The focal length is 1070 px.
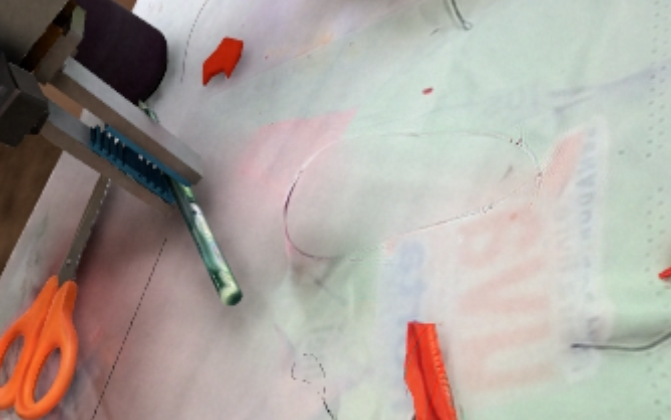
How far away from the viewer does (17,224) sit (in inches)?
83.60

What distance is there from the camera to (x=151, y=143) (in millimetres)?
457

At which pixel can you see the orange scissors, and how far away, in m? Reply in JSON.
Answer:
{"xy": [59, 328], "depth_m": 0.503}

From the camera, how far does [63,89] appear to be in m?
0.438

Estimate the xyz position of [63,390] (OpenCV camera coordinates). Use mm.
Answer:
(-126, 84, 487)

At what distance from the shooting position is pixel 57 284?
20.56 inches

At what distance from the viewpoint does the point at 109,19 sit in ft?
1.713

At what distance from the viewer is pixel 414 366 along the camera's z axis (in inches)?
14.76

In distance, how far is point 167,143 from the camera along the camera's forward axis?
1.529 ft

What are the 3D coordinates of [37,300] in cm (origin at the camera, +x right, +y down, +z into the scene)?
(-14.9, 4.5, 52.4)

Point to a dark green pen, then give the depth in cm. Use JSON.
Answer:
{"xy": [221, 268], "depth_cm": 43.2}

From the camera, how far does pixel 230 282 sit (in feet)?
1.399
